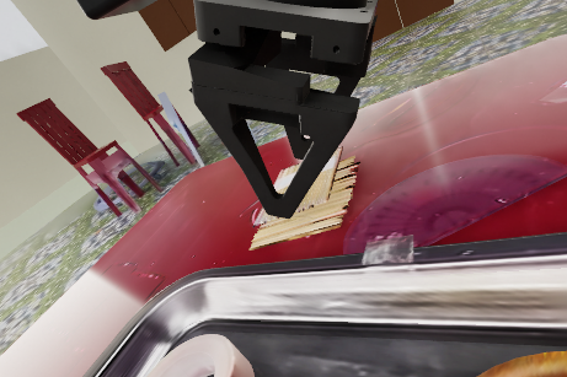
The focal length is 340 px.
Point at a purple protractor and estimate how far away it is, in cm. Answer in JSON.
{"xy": [445, 203], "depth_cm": 15.9}
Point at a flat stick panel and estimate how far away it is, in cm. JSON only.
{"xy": [333, 222], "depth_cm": 19.1}
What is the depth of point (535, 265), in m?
0.10
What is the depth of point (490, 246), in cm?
10.8
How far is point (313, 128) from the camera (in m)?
0.14
